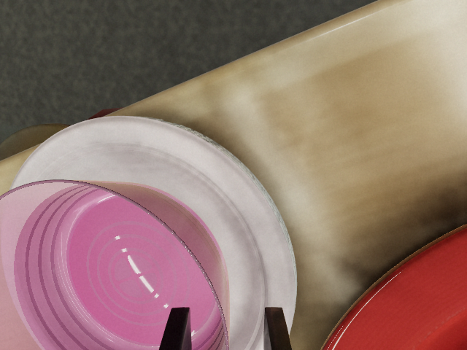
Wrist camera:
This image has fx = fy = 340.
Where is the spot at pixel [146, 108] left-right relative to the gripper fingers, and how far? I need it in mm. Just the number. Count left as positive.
40

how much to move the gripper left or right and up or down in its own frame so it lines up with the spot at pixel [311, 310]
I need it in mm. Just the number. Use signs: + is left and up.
-41, -15

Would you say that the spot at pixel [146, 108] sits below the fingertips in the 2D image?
no

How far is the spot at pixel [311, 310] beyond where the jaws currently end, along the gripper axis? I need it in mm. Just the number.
32

